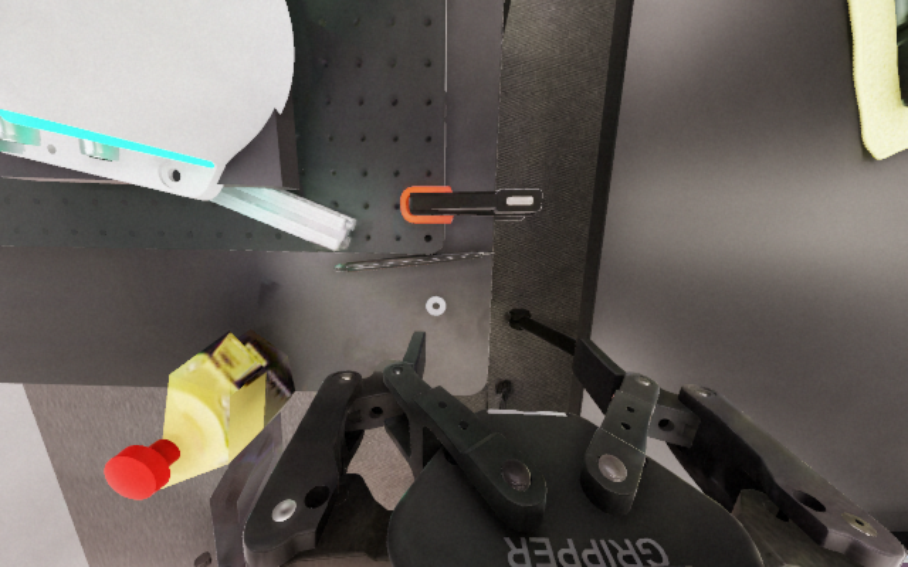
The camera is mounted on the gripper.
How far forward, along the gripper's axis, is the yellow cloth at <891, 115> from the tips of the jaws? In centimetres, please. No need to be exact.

10

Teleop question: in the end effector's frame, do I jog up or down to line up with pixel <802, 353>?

down

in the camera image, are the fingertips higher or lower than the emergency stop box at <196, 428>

Higher.

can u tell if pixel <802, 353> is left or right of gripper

right

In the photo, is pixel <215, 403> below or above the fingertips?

Below.

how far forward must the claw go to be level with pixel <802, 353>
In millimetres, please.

86

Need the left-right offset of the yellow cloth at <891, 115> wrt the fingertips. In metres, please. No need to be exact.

0.33 right

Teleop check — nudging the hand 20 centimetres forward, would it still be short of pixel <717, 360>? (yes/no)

No.

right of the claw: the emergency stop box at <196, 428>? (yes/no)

No.

